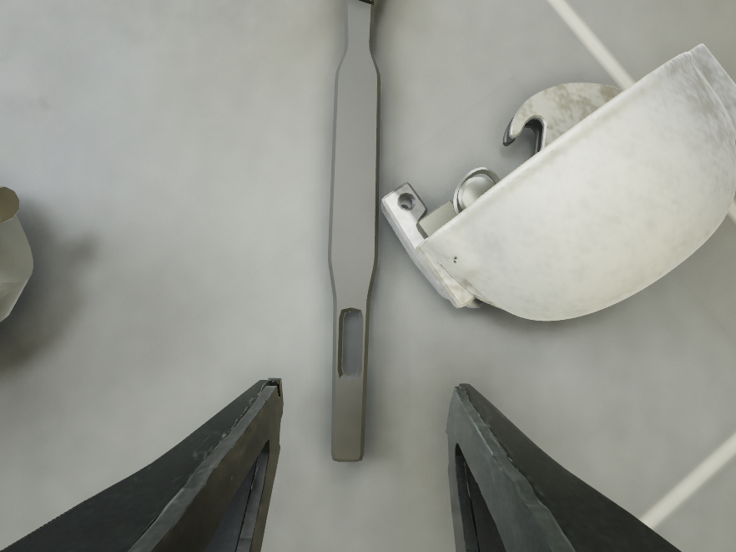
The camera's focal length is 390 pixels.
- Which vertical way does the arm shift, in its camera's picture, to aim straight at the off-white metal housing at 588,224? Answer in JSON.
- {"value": "up"}
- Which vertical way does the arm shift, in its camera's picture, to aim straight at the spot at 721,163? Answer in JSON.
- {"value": "up"}
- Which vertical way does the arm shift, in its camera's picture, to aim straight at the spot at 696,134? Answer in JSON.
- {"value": "up"}
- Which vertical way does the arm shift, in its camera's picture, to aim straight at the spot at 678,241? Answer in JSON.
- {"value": "up"}
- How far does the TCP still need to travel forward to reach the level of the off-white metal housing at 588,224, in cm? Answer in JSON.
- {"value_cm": 1.2}
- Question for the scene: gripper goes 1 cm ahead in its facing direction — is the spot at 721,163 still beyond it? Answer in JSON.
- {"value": true}
